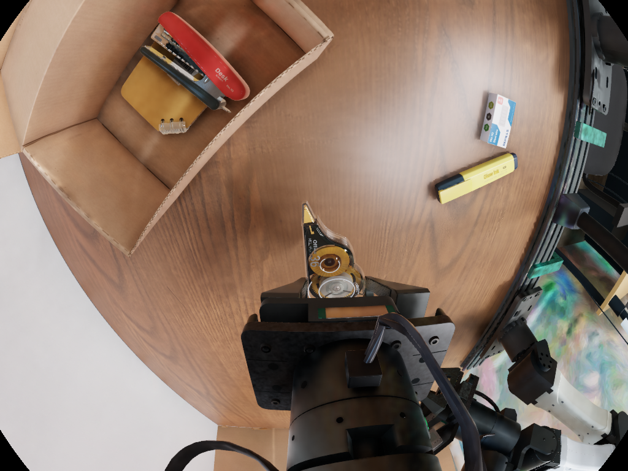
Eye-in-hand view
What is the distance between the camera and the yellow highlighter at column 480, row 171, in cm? about 22.3 centimetres
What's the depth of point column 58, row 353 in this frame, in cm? about 21.5 centimetres
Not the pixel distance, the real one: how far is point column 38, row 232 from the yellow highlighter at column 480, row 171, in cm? about 58.4 centimetres
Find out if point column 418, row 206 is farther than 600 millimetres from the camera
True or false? false
